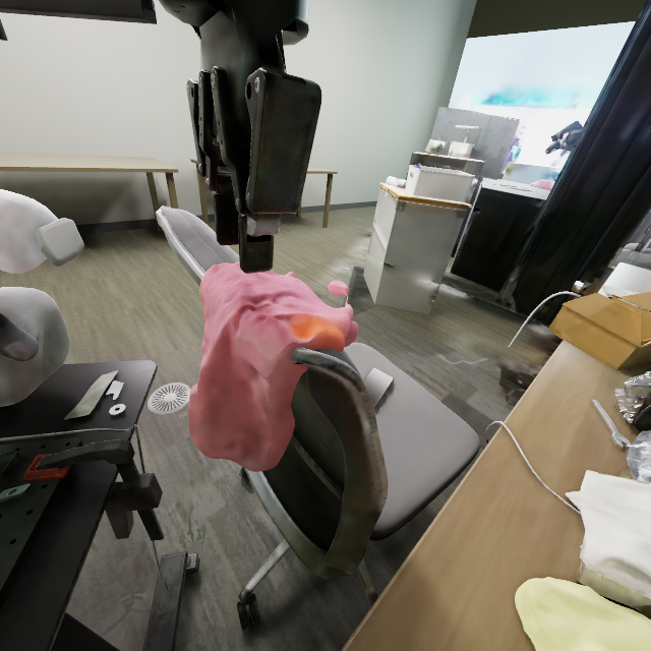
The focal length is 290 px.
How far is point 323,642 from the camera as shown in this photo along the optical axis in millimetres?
799

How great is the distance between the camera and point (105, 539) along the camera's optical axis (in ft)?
3.068

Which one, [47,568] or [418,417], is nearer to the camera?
[47,568]

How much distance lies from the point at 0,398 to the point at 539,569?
706mm

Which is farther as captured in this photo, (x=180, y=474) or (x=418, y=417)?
(x=180, y=474)

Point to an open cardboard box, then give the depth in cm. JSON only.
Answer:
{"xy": [628, 337], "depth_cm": 76.4}

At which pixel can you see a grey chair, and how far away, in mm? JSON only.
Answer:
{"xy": [392, 453], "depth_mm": 683}

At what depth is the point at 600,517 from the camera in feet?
1.453

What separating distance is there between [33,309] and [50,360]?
7.5 cm

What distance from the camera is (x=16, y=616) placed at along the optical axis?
24.3cm

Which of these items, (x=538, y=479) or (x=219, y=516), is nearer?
(x=538, y=479)

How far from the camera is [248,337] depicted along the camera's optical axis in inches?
8.10

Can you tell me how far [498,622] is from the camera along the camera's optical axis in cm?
34.8

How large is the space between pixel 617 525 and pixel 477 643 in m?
0.280

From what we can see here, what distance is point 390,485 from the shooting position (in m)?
0.618

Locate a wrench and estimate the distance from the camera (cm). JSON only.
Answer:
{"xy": [611, 426], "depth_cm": 61.9}

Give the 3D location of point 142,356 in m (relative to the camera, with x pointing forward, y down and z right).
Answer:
(1.640, 0.175, -1.028)

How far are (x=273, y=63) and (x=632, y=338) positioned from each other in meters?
1.040

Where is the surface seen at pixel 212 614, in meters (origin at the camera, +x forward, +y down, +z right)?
(0.820, 0.815, -0.319)

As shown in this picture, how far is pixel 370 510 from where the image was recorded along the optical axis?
450 millimetres
